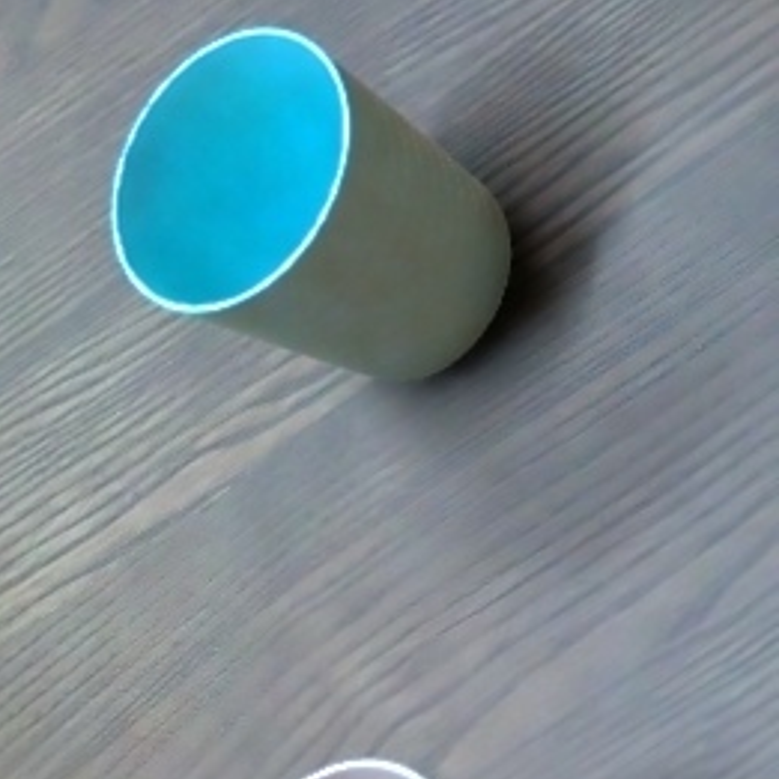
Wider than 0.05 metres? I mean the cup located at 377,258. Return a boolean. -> true
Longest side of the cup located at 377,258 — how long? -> 0.10 metres
